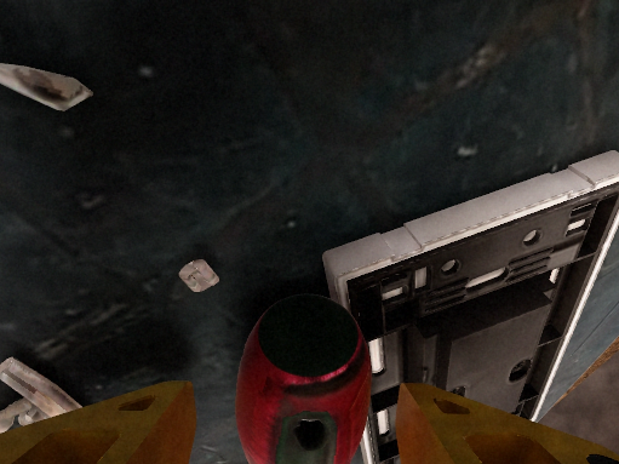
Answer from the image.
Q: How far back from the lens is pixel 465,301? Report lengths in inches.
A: 4.1
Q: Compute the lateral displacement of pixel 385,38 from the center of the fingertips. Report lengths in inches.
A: right: 0.6
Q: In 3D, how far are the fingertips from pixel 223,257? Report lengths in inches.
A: 1.4
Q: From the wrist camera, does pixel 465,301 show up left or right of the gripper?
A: right
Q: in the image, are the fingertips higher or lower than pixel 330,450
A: higher
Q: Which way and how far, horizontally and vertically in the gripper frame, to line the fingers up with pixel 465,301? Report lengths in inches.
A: right: 1.6, then up: 0.5
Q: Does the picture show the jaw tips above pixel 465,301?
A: no
